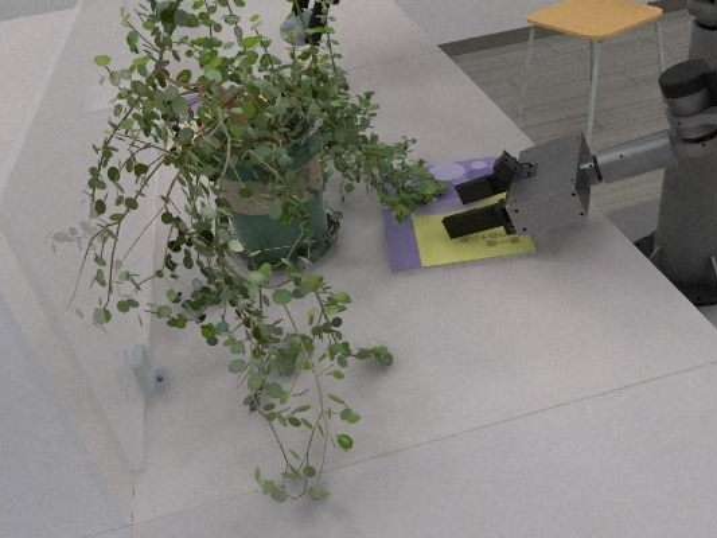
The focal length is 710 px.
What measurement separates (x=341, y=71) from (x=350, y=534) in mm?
644

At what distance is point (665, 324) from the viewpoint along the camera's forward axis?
73.5cm

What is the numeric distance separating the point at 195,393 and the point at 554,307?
0.398 m

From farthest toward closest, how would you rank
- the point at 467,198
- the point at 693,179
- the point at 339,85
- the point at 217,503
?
the point at 693,179, the point at 339,85, the point at 467,198, the point at 217,503

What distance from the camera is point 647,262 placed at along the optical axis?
2.696ft

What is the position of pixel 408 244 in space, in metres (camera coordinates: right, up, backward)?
(0.064, 0.032, -0.911)

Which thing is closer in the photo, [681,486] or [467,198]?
[681,486]

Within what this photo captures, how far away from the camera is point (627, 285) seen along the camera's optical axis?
0.794 meters

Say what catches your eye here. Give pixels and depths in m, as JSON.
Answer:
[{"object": "green potted plant", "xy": [246, 144], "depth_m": 0.667}, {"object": "chair", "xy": [603, 16], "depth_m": 2.520}]

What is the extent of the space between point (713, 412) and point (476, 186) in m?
0.421

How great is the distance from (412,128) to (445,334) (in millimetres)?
524

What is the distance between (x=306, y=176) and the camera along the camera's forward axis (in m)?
0.811

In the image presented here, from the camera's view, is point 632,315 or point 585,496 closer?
point 585,496

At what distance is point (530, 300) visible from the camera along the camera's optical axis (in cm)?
79.6

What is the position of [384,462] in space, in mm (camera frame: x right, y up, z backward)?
(23, -174, -644)

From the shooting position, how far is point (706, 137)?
0.758 m

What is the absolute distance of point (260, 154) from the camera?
0.647 metres

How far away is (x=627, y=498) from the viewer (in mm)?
579
